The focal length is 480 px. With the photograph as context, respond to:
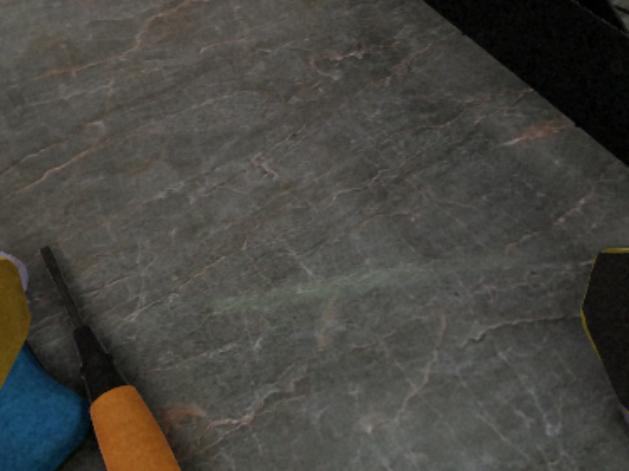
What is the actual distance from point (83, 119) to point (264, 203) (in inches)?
5.64

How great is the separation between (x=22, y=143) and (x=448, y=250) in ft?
0.868

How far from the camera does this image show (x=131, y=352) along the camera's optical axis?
0.704 ft

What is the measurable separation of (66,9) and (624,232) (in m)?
0.416

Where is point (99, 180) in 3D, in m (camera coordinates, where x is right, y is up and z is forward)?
(-0.125, 0.032, 0.274)

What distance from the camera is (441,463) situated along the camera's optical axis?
182 mm

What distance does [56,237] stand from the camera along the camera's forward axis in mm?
254

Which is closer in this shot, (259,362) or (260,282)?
(259,362)

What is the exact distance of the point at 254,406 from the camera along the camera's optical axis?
0.198 metres

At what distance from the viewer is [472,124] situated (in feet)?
0.905

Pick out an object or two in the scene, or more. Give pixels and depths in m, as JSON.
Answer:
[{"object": "black wire dish rack", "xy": [577, 42], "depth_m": 0.216}, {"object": "screwdriver", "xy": [136, 466], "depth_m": 0.167}]

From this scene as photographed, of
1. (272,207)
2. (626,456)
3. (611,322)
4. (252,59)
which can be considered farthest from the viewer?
(252,59)

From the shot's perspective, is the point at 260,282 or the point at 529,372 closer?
the point at 529,372

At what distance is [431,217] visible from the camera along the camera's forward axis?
24.3 cm

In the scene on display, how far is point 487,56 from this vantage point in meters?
0.307

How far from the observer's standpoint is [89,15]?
370 mm

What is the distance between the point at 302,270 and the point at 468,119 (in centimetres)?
13.4

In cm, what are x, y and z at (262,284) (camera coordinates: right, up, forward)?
(-2.5, -2.3, 22.9)
